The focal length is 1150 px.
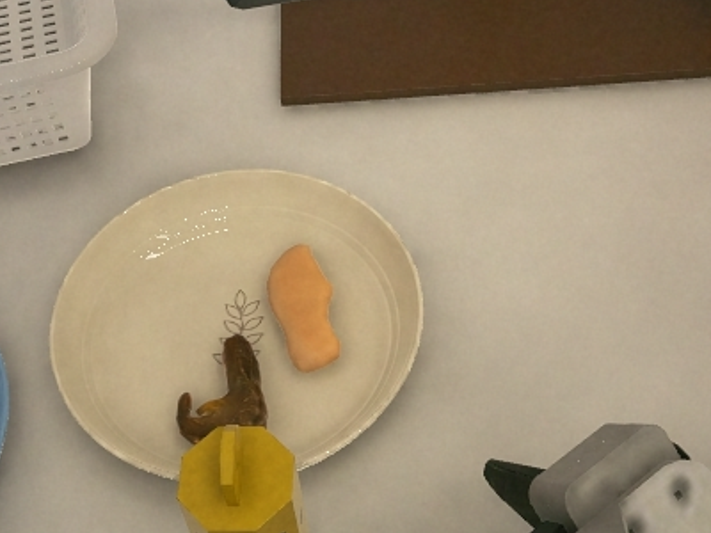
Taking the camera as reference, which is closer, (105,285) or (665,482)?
(665,482)

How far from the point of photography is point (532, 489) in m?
0.363

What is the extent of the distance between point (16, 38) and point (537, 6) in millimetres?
364

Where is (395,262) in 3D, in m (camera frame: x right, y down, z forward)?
(0.022, -0.003, 0.644)

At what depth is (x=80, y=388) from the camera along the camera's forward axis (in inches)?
23.99

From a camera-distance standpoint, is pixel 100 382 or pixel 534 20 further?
pixel 534 20

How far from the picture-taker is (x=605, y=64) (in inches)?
29.41

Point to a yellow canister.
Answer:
[239,482]

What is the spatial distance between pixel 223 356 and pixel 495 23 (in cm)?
31.1

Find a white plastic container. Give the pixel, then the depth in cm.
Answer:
[96, 9], 65.9 cm

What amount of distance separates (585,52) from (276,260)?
9.96 inches

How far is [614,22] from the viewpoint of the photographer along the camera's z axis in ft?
2.530

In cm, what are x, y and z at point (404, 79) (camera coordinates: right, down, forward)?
(3.2, -12.2, 74.9)

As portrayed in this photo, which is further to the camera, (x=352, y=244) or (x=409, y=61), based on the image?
(x=409, y=61)

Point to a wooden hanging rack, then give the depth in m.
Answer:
[404, 11], 0.790 m

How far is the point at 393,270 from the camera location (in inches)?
25.37

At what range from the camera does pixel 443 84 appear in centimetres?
74.4

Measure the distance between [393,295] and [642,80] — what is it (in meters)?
0.237

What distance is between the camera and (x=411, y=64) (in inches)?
29.80

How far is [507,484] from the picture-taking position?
1.654ft
